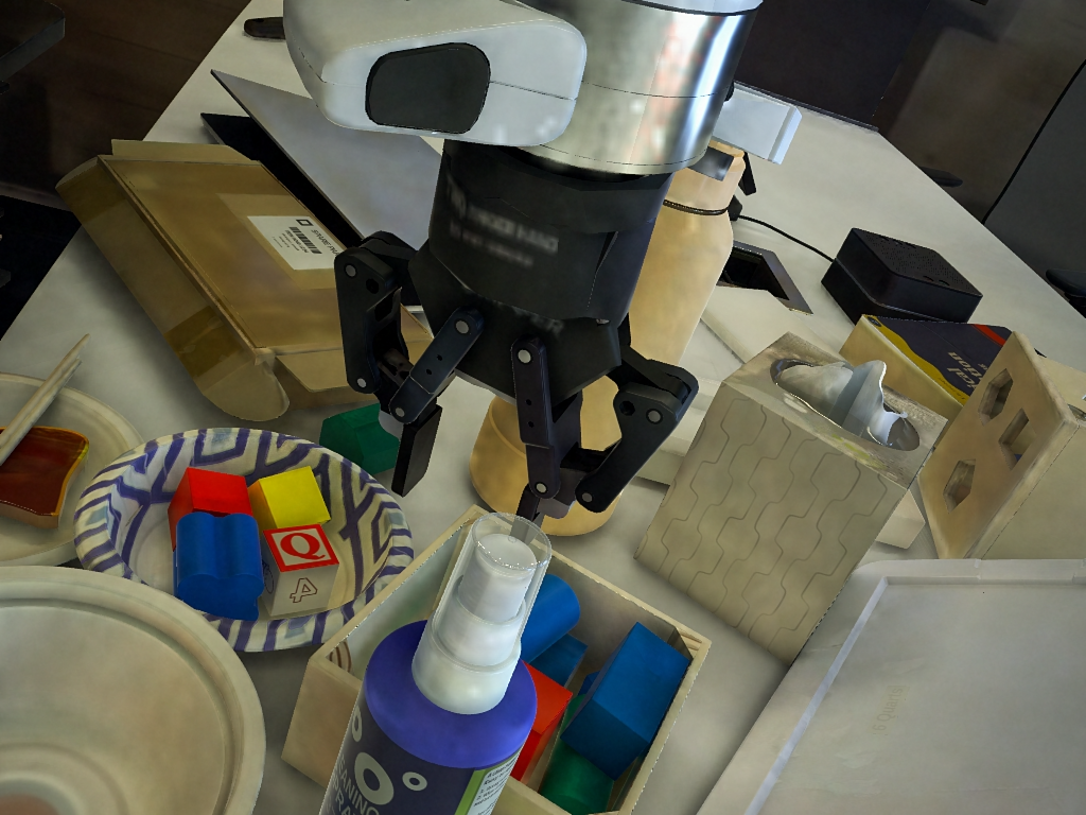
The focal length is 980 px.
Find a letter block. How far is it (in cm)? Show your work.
Pixel: (307, 554)
Opposite edges: (293, 526), (303, 610)
Apparent size = √((303 - 293)² + (610 - 526)²) = 85 px
Real size ≈ 3.9 cm
Distance = focal length × real size / apparent size = 980 × 3.9 / 85 = 45.0 cm
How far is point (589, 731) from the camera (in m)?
0.40
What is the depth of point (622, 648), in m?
0.42
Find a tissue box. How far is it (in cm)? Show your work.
Pixel: (752, 517)
Opposite edges: (701, 605), (863, 362)
Apparent size = √((863 - 701)² + (605 - 362)²) = 292 px
Real size ≈ 16.4 cm
Distance = focal length × real size / apparent size = 980 × 16.4 / 292 = 55.0 cm
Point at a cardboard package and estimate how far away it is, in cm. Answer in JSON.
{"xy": [150, 215], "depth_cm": 64.7}
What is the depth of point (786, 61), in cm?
195.3
